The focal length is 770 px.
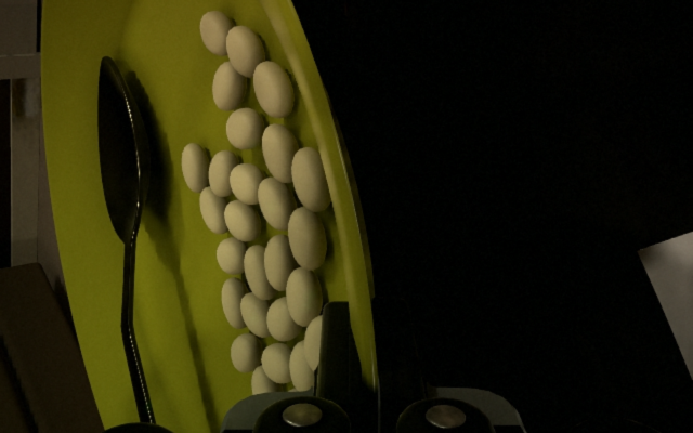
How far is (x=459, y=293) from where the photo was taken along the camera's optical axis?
0.281 m

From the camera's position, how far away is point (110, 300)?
0.258m

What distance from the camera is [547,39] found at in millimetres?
231

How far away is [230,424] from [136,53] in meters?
0.142

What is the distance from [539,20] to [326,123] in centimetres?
14.5

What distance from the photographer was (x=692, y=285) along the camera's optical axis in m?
0.204

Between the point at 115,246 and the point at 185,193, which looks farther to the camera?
the point at 115,246

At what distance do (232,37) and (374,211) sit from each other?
0.555ft

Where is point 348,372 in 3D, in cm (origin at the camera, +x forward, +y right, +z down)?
(11.1, 0.0, 2.3)

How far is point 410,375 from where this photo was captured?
10.9 cm

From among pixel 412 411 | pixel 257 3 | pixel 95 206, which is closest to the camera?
pixel 412 411

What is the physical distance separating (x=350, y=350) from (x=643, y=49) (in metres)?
0.135

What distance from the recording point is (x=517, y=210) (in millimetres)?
252

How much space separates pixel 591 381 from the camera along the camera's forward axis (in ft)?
0.782

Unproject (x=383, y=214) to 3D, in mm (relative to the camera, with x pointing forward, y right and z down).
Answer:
(311, 15, -1)

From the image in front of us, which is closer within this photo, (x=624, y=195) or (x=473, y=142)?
(x=624, y=195)

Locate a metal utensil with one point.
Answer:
[128, 169]

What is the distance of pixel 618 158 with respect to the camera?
218 mm
